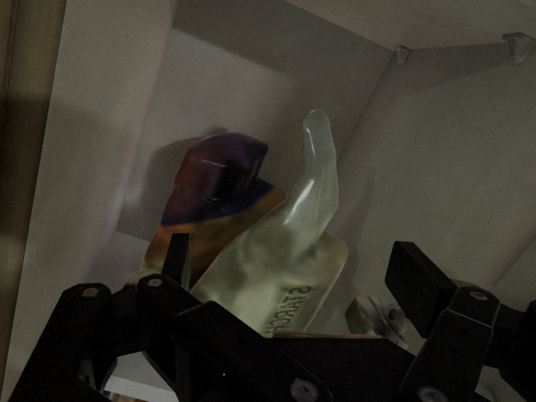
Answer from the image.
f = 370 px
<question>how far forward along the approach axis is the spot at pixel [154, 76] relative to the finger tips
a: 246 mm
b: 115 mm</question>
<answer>a</answer>
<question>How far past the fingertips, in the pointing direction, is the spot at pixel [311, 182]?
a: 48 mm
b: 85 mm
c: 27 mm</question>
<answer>b</answer>
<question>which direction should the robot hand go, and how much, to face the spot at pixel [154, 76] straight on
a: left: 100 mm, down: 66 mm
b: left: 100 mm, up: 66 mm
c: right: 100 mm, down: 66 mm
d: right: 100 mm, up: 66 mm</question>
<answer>b</answer>
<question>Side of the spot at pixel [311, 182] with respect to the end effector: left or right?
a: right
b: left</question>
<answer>a</answer>
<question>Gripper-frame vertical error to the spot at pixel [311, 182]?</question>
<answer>Up: 5 mm</answer>
